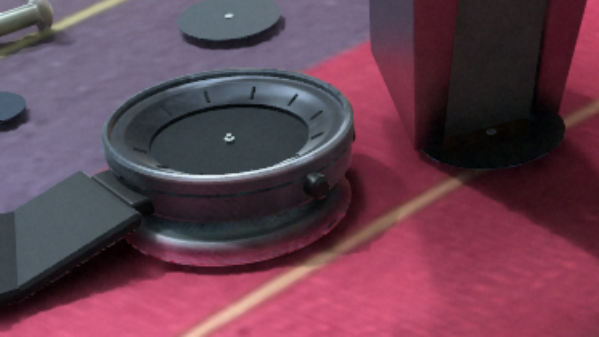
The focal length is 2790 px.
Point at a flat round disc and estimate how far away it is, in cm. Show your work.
Location: (469, 150)
Edges: (438, 162), (565, 130)
Apparent size = √((565 - 438)² + (162 - 130)²) = 131 px
Physical size ≈ 1.9 cm
Distance from the camera = focal length × physical size / apparent size = 2790 × 1.9 / 131 = 40.5 cm
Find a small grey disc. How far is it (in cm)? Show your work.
Location: (222, 26)
Edges: (178, 18), (279, 18)
Apparent size = 279 - 178 = 101 px
Physical size ≈ 1.6 cm
Distance from the camera = focal length × physical size / apparent size = 2790 × 1.6 / 101 = 44.2 cm
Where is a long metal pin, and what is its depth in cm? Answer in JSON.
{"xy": [44, 21], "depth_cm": 44.4}
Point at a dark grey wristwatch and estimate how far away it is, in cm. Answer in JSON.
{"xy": [238, 166], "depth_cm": 38.5}
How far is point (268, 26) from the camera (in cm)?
44.0
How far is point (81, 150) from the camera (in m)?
0.410
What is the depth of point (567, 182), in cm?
39.1
